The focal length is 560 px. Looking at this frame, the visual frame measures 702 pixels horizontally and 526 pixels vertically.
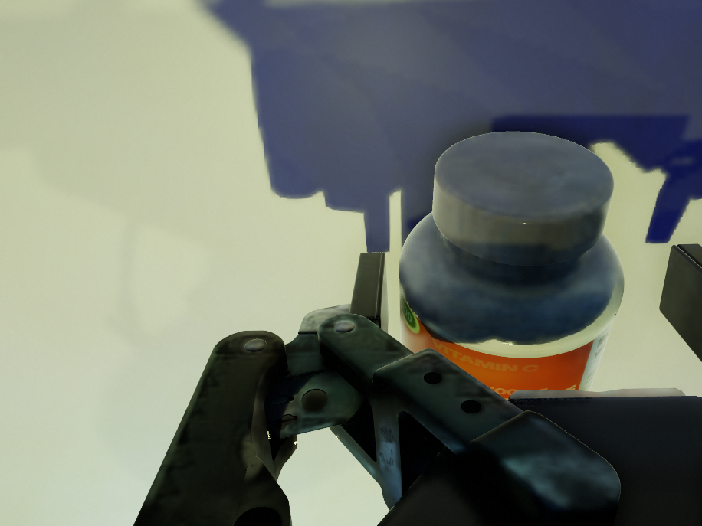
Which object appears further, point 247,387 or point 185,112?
point 185,112

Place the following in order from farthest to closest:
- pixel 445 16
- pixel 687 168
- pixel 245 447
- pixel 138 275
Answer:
1. pixel 138 275
2. pixel 687 168
3. pixel 445 16
4. pixel 245 447

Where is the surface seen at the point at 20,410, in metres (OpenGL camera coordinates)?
(-0.138, -0.062, -0.241)

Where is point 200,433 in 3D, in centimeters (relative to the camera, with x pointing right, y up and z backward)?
(-2.4, -2.7, -9.0)

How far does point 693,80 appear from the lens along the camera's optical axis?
138mm

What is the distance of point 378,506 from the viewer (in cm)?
28.2

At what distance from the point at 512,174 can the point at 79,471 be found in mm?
251

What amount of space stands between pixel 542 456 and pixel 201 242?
13.4 cm

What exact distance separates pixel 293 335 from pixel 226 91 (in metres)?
0.09

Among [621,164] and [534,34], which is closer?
[534,34]

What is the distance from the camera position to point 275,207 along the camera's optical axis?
0.17 m

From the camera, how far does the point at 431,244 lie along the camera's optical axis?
0.453 feet

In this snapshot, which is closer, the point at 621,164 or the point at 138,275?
the point at 621,164

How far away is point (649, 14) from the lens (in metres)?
0.13

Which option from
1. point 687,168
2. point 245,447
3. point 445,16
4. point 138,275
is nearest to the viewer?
point 245,447

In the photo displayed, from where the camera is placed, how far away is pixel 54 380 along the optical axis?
22.8 cm

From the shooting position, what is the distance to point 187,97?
14.9cm

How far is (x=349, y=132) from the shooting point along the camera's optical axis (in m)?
0.15

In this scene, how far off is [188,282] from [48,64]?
0.07 meters

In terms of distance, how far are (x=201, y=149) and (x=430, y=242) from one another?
0.07 metres

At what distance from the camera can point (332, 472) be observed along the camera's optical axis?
0.26m

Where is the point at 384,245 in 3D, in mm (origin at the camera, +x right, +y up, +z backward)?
(11, 6, -176)

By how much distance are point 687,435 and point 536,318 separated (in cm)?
4.1
